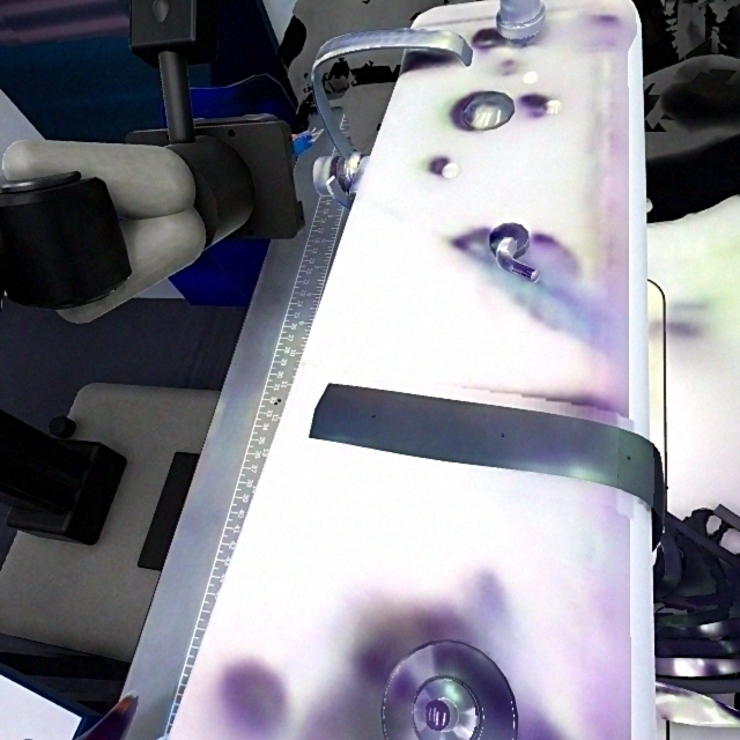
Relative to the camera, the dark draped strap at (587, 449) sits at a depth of 13.7 centimetres.
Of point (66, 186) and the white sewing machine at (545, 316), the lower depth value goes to the white sewing machine at (545, 316).
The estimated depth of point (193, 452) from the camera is 107.8 centimetres.
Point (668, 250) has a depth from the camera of 40.7 centimetres.
